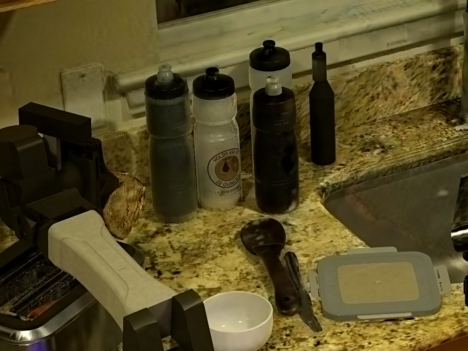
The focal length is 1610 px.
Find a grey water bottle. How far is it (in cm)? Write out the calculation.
Location: (177, 147)
Edge pixels: (149, 160), (194, 157)
Apparent size = sqrt((194 - 149)**2 + (160 - 157)**2) = 45 px
Actual size ~ 7.2 cm
Depth = focal length * actual size / apparent size = 1610 * 7.2 / 45 = 257.6 cm
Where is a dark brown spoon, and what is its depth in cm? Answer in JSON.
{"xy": [268, 234], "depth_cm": 254.2}
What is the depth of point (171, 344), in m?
2.299
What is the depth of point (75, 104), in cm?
261.1
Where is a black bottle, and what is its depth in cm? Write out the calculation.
Location: (284, 199)
Edge pixels: (253, 160), (298, 158)
Apparent size = sqrt((298 - 253)**2 + (160 - 158)**2) = 45 px
Actual size ~ 7.2 cm
Depth = focal length * actual size / apparent size = 1610 * 7.2 / 45 = 257.6 cm
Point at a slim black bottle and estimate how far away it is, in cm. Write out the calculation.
Location: (326, 143)
Edge pixels: (320, 42), (323, 165)
Apparent size = sqrt((323 - 320)**2 + (165 - 42)**2) = 123 px
Actual size ~ 21.7 cm
Depth = focal length * actual size / apparent size = 1610 * 21.7 / 123 = 284.0 cm
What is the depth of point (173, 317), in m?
1.788
